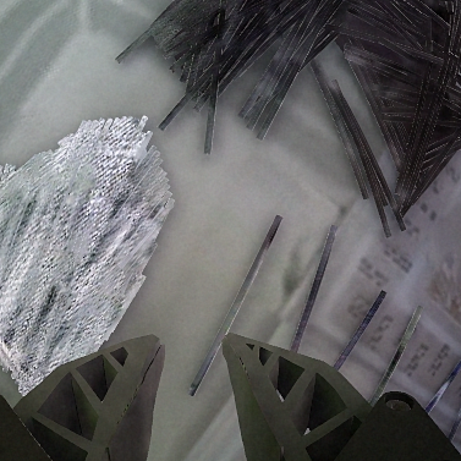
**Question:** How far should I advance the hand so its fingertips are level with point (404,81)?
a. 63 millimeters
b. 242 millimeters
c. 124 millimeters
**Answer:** c.

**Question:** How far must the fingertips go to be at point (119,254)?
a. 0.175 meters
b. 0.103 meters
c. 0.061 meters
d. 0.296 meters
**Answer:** b.

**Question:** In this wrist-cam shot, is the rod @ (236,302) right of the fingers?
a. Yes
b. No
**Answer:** a.

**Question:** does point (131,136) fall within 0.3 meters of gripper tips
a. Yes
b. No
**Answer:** a.

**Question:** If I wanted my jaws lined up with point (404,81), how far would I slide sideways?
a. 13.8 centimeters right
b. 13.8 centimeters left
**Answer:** a.

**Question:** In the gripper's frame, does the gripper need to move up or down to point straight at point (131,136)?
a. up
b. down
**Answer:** a.

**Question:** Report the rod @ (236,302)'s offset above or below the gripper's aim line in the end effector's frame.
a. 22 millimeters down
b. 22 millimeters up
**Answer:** a.

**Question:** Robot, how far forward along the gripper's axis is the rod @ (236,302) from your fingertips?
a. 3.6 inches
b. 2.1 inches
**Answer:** a.

